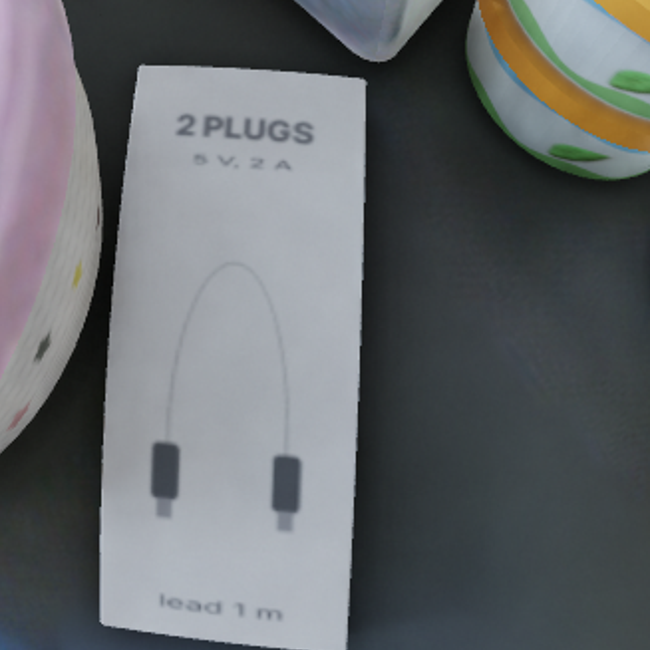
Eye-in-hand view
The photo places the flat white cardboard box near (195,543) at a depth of 7.3 inches.
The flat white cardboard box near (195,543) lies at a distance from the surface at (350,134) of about 5.2 inches.
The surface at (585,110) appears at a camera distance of 7.1 inches.
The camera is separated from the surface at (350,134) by 8.1 inches.
